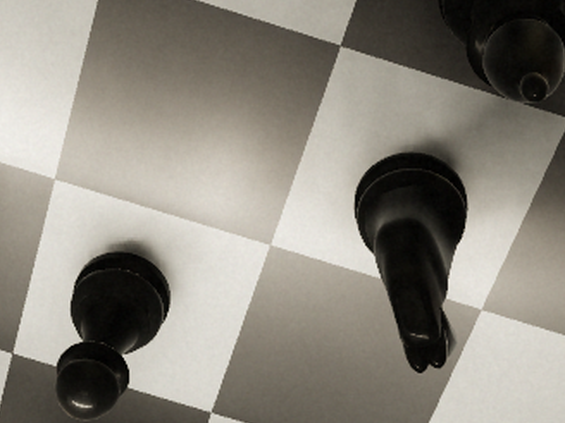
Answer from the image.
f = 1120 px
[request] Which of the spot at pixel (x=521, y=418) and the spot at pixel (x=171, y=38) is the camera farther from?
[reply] spot at pixel (x=521, y=418)
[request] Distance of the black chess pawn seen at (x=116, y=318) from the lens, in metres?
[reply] 0.133
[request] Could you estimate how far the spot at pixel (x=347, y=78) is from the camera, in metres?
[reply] 0.128
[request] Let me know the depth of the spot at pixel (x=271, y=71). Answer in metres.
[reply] 0.128
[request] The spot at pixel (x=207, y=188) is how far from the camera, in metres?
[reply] 0.135
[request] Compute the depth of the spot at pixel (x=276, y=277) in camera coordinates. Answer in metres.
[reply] 0.141
